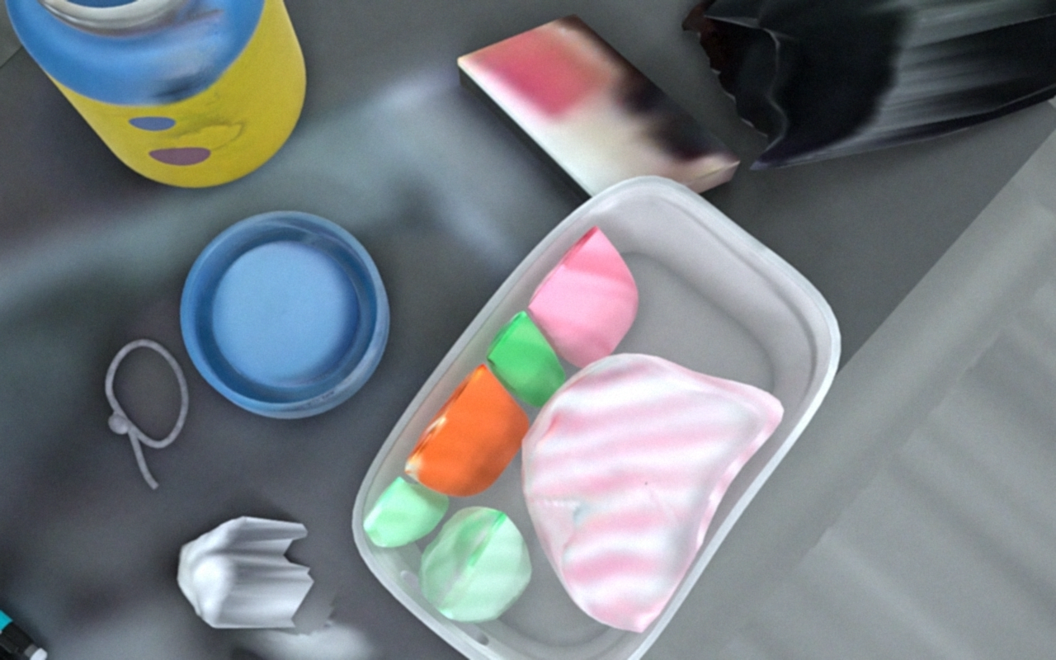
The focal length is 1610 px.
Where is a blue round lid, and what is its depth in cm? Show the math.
Location: (256, 289)
Opposite edges: (212, 240), (359, 388)
Size in the image = sqrt((359 - 212)^2 + (388 - 240)^2) = 209 px
Physical size ≈ 9.4 cm
Depth = focal length * physical size / size in the image = 1610 * 9.4 / 209 = 72.4 cm
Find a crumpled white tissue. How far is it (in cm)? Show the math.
Location: (249, 560)
Opposite edges: (178, 572), (307, 572)
Size in the image = 307 - 178 = 129 px
Physical size ≈ 5.8 cm
Depth = focal length * physical size / size in the image = 1610 * 5.8 / 129 = 72.4 cm
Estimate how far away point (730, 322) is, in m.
0.748
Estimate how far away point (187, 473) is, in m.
0.738
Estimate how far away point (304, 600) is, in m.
0.728
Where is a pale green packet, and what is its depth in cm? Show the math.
Location: (477, 566)
Opposite edges: (435, 607), (515, 527)
Size in the image = sqrt((515 - 435)^2 + (607 - 527)^2) = 113 px
Physical size ≈ 4.7 cm
Depth = focal length * physical size / size in the image = 1610 * 4.7 / 113 = 67.0 cm
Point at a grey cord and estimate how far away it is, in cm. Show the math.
Location: (122, 424)
Opposite edges: (113, 414), (186, 414)
Size in the image = 186 - 113 = 73 px
Physical size ≈ 3.4 cm
Depth = focal length * physical size / size in the image = 1610 * 3.4 / 73 = 75.0 cm
